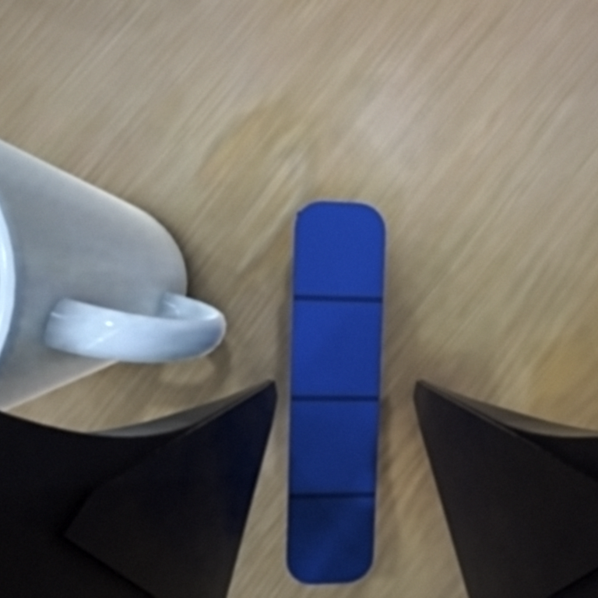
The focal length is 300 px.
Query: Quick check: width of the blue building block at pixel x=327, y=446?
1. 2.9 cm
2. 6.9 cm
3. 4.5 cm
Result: 1
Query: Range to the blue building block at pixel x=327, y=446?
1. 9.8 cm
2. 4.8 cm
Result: 1
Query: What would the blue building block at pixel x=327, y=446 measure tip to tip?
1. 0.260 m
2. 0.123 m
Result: 2
